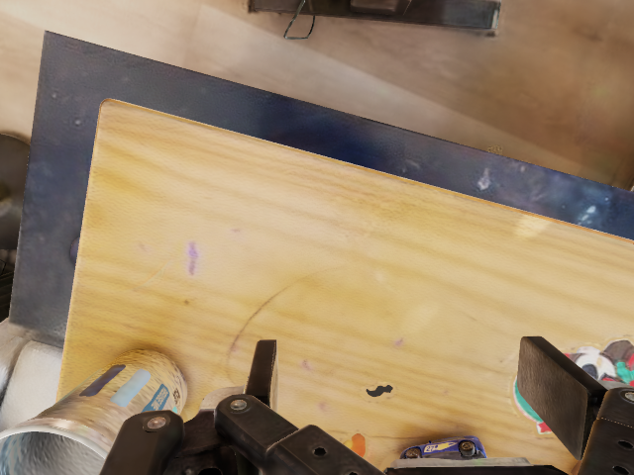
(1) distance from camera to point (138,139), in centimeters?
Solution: 31.9 centimeters
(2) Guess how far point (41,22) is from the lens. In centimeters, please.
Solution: 120.0 centimeters
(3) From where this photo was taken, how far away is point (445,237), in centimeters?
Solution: 32.3 centimeters
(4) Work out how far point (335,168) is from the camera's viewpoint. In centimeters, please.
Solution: 31.6 centimeters
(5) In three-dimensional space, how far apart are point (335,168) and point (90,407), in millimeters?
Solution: 218 millimeters
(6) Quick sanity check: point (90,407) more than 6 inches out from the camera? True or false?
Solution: True
